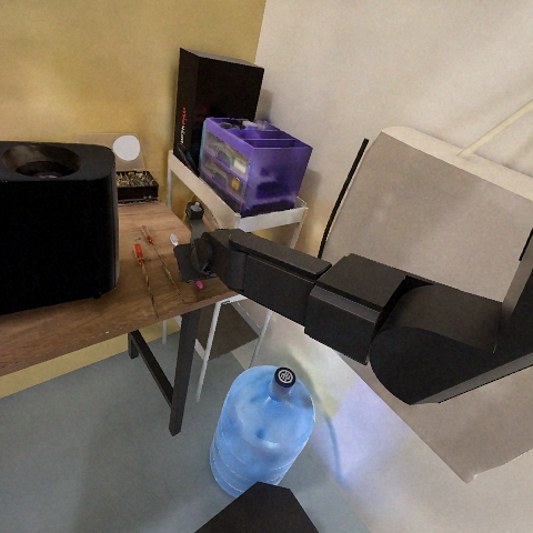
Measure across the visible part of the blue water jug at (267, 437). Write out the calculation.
Actual size ≈ 23.3 cm
Edges: (221, 414), (299, 453)
Size in pixels = √((299 - 221)² + (453 - 414)²) = 87 px
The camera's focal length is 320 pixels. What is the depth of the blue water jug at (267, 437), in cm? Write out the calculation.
Distance = focal length · actual size / size in pixels = 320 · 23.3 / 87 = 85.7 cm
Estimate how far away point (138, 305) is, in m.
0.558
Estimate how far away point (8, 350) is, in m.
0.443
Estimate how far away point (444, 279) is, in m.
0.480
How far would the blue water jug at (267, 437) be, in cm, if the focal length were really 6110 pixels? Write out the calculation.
Distance = focal length · actual size / size in pixels = 6110 · 23.3 / 87 = 1636.4 cm
